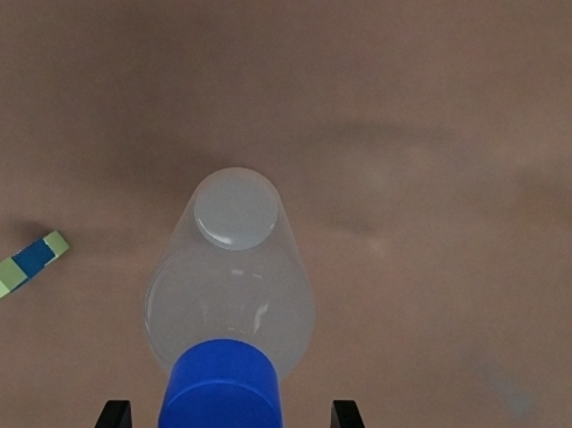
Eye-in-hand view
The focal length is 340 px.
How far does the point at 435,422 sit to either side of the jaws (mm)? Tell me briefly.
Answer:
That's 199 millimetres to the right.
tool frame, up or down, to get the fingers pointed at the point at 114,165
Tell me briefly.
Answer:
Shift up.
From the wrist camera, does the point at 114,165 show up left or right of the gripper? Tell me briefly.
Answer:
Left, no doubt.
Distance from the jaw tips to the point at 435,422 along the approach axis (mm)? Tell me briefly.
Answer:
Close to 201 millimetres.
